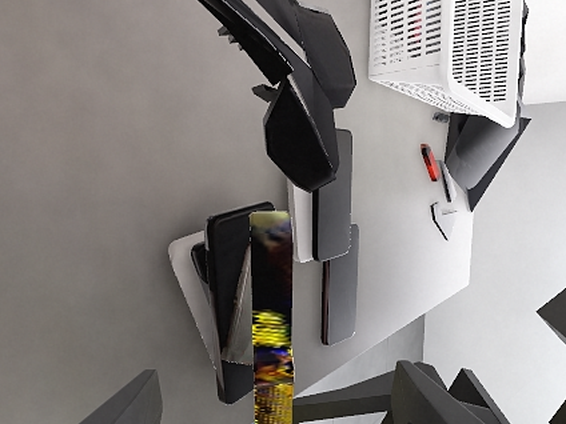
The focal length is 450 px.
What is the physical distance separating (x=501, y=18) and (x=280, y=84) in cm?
78.3

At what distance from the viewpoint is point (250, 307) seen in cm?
37.1

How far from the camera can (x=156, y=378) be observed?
10.9 cm

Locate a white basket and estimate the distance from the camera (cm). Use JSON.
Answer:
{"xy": [430, 71], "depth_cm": 54.8}

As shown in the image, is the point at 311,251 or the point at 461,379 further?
the point at 311,251

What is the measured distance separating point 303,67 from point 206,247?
0.570 feet

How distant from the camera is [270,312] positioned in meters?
0.12

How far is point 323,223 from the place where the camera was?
0.49 metres

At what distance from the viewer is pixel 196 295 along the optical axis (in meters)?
0.36

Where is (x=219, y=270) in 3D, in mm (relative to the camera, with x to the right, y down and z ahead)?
(-49, 46, 348)

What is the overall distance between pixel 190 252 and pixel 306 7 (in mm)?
193

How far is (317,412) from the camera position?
177 millimetres

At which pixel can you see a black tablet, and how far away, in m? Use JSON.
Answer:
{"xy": [235, 383], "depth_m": 0.370}

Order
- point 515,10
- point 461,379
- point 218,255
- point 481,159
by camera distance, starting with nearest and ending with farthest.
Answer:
point 461,379
point 218,255
point 515,10
point 481,159

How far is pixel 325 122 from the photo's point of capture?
0.22 meters

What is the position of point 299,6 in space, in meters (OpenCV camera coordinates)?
(0.009, -0.113, 0.259)

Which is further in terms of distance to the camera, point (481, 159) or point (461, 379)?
point (481, 159)

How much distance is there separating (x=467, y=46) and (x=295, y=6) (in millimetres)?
712

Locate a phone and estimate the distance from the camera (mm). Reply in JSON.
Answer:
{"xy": [341, 307], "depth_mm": 568}

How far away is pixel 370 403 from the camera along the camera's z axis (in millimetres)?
180
